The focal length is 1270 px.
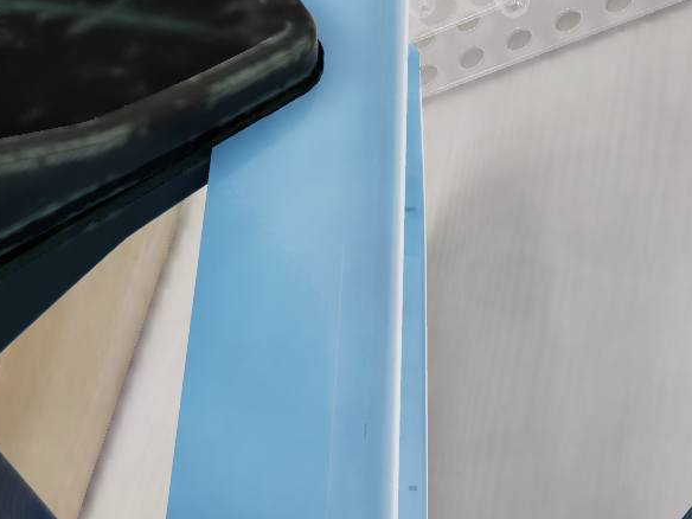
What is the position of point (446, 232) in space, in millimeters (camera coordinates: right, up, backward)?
(34, 9, -435)

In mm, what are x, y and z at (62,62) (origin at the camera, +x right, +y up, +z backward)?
(-29, 20, -131)

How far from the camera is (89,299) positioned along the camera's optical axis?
1.530ft

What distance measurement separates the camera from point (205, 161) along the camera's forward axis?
134mm

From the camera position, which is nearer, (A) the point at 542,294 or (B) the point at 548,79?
(A) the point at 542,294

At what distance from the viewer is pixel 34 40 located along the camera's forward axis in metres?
0.132

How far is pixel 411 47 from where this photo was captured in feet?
1.221

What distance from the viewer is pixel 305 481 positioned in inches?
4.41

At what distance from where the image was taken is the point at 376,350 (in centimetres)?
12.2

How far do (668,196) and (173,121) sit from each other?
0.294 metres

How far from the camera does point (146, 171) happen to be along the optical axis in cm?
12.9

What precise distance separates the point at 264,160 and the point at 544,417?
0.262m

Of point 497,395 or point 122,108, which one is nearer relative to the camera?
point 122,108

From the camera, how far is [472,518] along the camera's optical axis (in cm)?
37.3

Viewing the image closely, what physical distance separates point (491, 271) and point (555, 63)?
0.085m

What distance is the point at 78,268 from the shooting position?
13.2 centimetres

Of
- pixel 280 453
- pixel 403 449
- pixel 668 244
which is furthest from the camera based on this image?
pixel 668 244

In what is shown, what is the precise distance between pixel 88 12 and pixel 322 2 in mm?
26

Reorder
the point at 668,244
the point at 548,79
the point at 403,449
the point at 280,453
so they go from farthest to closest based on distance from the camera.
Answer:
the point at 548,79 > the point at 668,244 > the point at 403,449 > the point at 280,453

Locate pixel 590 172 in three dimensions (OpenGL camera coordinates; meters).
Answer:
(0.081, 0.029, -0.416)

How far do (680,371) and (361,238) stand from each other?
25.6cm

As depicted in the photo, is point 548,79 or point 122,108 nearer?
point 122,108
